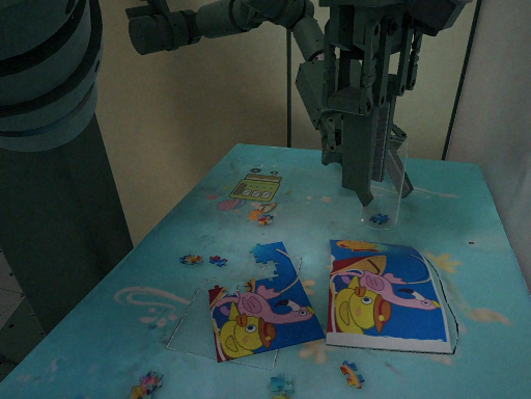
The curled picture card is roughly 11 cm across.
In camera coordinates, the partly built jigsaw puzzle located at (x=263, y=307) has a depth of 38 cm.
From the partly built jigsaw puzzle located at (x=263, y=307) to the curled picture card located at (x=361, y=287) it is 10 cm.
